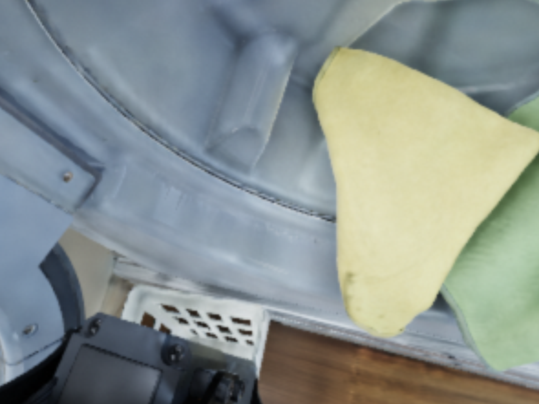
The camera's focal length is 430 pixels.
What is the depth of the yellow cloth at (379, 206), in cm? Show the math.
True size ~ 9.7 cm
Edges: (340, 283), (443, 84)
Size in the image = sqrt((443 - 340)**2 + (283 - 84)**2) = 224 px
Depth = focal length * true size / size in the image = 430 * 9.7 / 224 = 18.6 cm
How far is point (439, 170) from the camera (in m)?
0.187
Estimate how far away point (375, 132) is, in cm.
19.4
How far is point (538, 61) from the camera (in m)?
0.206
